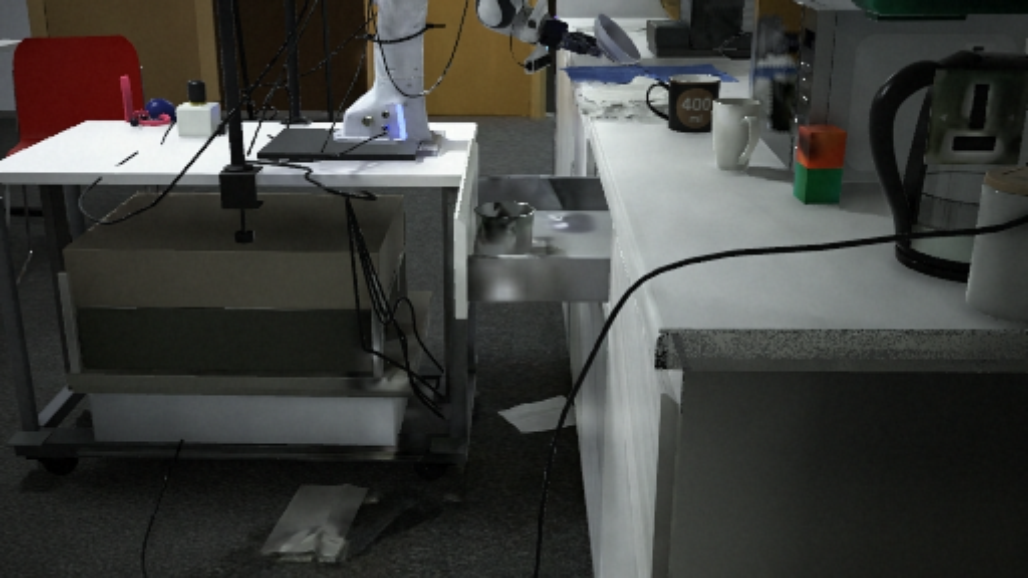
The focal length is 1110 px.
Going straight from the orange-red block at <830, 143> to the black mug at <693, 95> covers 1.6 ft.
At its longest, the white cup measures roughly 0.4 ft.
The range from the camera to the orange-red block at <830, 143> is 4.9 ft.
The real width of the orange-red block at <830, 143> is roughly 0.2 ft.
